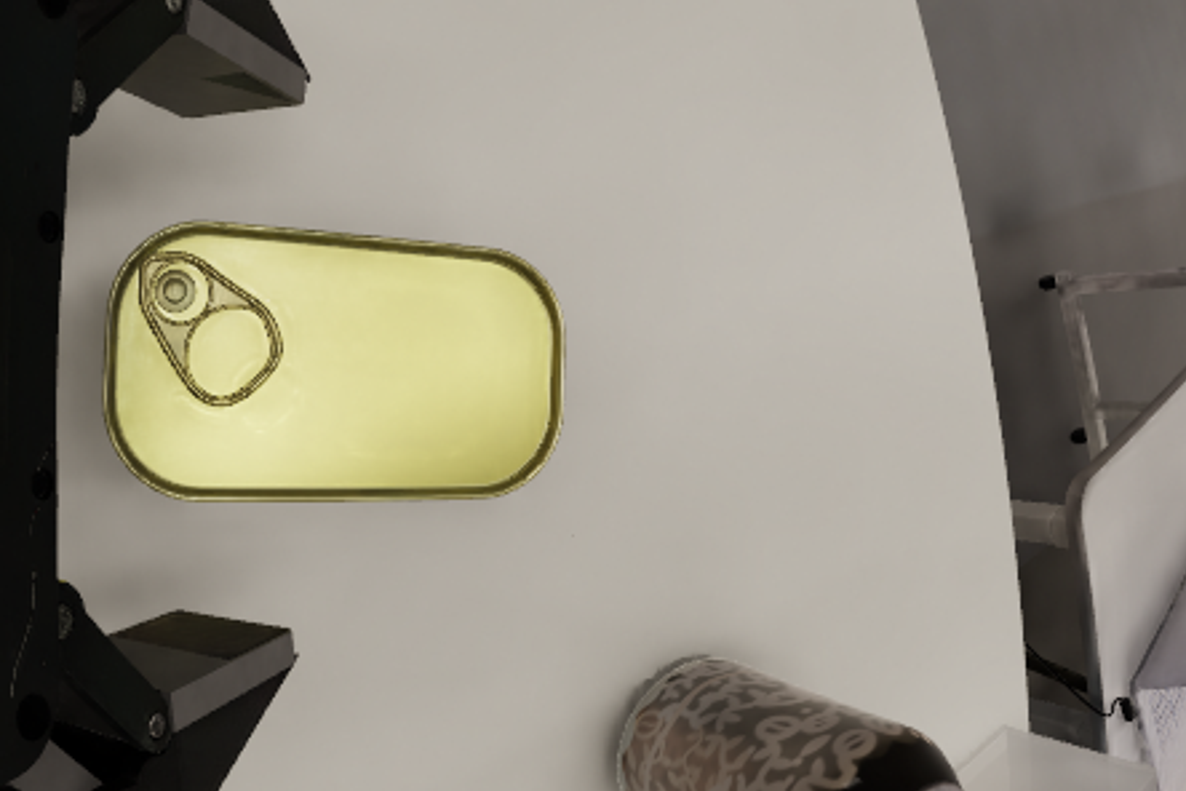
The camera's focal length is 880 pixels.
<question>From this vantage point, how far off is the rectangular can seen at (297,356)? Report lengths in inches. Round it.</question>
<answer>Looks like 7in.</answer>
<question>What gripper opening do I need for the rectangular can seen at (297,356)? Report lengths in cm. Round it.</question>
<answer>Just about 6cm.</answer>
